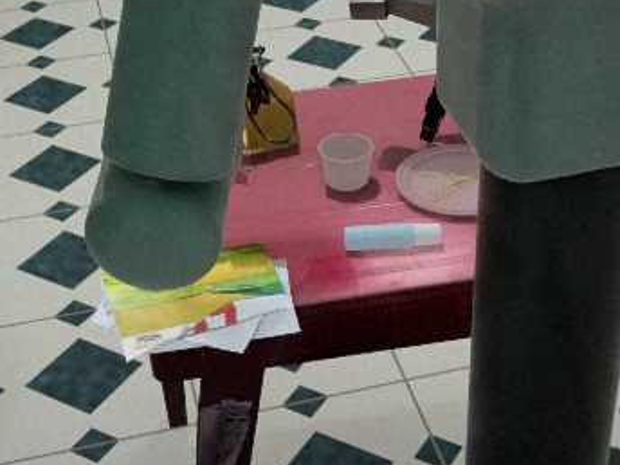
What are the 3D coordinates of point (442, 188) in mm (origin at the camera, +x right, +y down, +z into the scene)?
(156, -52, 1431)

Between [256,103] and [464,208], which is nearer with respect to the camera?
[256,103]

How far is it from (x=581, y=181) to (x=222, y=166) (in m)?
0.279

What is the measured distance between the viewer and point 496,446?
1.054m

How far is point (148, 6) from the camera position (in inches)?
28.11

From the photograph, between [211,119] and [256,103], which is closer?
[211,119]

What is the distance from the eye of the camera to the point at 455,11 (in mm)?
852

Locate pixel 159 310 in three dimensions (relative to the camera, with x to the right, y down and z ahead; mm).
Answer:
(-156, 81, 1261)

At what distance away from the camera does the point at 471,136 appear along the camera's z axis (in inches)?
34.05

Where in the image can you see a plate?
(444, 157)

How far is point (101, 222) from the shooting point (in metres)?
0.749

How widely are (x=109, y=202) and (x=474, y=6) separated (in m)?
0.275

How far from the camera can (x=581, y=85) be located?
0.812 m

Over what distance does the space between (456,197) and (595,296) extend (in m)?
0.489

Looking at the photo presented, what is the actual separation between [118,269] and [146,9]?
16.5 cm

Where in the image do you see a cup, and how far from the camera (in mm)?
[341, 157], 1474 mm

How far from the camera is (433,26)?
1.414 m

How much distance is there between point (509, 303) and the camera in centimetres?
96.0

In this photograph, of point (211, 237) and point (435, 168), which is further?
point (435, 168)
